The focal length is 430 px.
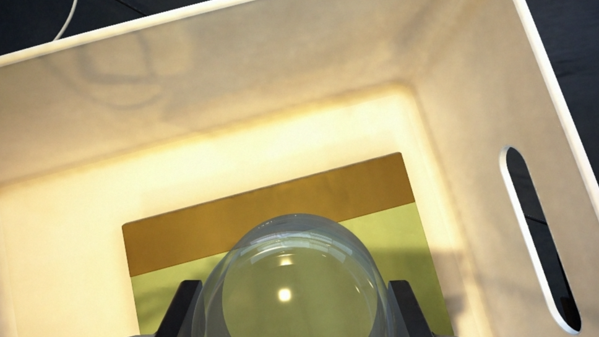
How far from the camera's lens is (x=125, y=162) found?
13.56 inches

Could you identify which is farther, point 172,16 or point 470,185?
point 470,185

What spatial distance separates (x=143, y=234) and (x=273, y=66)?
14.7 cm

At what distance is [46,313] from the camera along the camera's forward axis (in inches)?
12.92

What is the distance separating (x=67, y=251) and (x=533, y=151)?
0.332 metres

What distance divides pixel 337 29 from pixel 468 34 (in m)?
0.074

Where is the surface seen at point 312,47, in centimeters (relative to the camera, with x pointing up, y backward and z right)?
(7.3, -25.6, 0.8)

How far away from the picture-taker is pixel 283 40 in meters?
0.241

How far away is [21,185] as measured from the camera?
0.343 metres

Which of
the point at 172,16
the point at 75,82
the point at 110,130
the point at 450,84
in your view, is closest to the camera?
the point at 172,16

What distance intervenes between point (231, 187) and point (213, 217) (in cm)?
4.7

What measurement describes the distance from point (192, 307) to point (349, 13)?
17.2 centimetres

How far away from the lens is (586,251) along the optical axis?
18.8 centimetres

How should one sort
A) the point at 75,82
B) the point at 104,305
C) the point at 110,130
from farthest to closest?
the point at 104,305 > the point at 110,130 > the point at 75,82

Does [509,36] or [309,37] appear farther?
[309,37]

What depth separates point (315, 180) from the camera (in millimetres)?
300

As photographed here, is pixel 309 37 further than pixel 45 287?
No

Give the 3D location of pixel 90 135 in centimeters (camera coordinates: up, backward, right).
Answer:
(2.3, -29.5, -14.4)

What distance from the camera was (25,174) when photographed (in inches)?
13.10

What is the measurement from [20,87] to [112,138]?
9.4 cm

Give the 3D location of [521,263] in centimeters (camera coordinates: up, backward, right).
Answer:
(-5.5, -24.6, 12.9)

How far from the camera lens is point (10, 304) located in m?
0.329

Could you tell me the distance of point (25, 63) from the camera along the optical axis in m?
0.202
